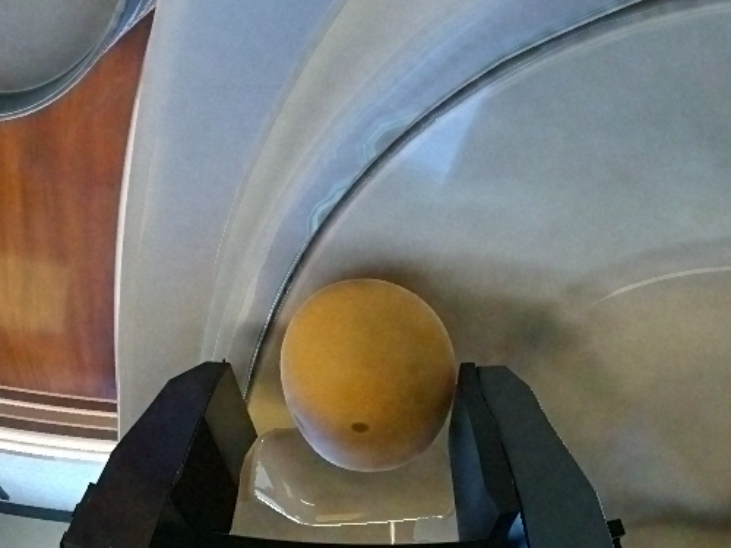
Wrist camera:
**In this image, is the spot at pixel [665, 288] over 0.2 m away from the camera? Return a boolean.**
false

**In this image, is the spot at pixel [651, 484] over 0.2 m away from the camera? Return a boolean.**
false

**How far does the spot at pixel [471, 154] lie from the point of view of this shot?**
about 0.061 m

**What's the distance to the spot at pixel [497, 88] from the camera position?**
about 0.045 m

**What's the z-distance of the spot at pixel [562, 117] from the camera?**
about 0.048 m

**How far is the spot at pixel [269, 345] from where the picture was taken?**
about 0.109 m

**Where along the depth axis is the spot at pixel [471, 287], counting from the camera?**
about 0.107 m

